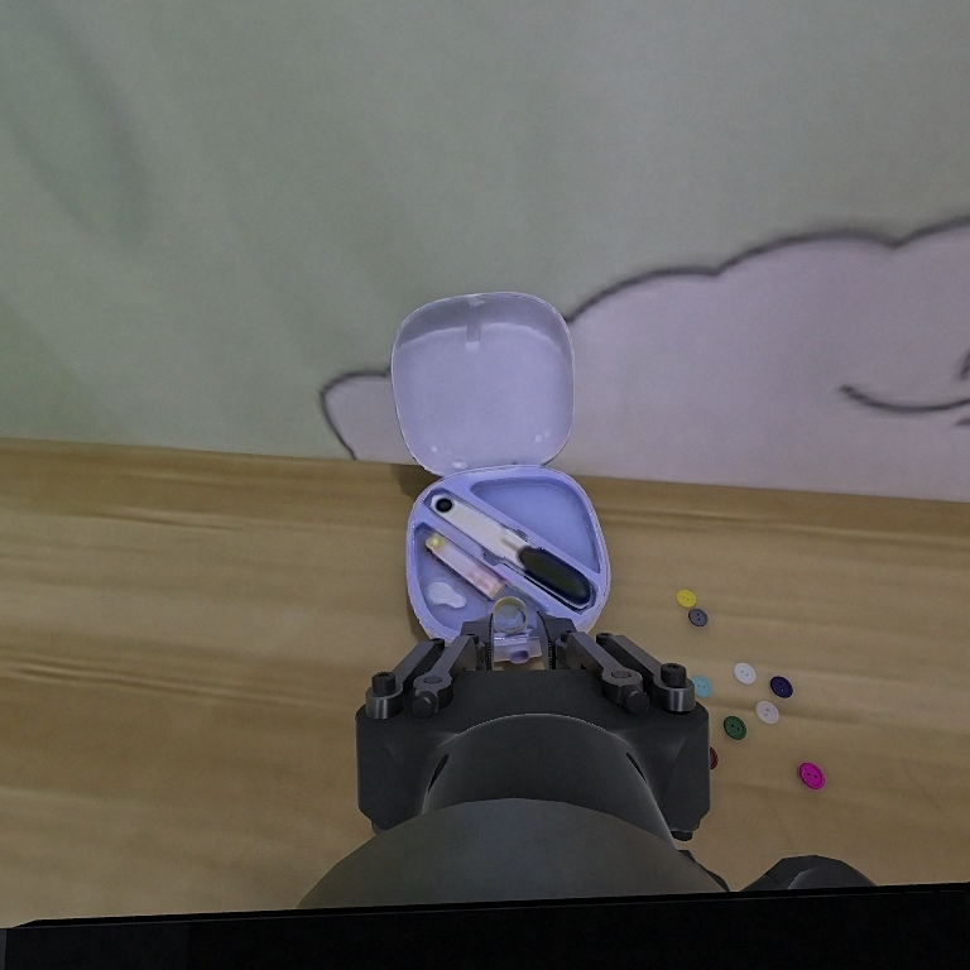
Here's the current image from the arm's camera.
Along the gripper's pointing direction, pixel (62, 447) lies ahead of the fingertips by 14.6 centimetres.
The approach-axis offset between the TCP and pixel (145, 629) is 4.8 centimetres.
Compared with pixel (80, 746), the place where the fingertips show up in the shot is higher.
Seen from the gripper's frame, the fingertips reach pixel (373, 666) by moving 8.5 centimetres left, 4.0 centimetres down and 3.2 centimetres forward.
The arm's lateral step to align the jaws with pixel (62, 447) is 39.3 centimetres left.
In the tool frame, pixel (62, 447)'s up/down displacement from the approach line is 10.1 centimetres up.
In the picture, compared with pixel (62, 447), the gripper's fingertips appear lower.
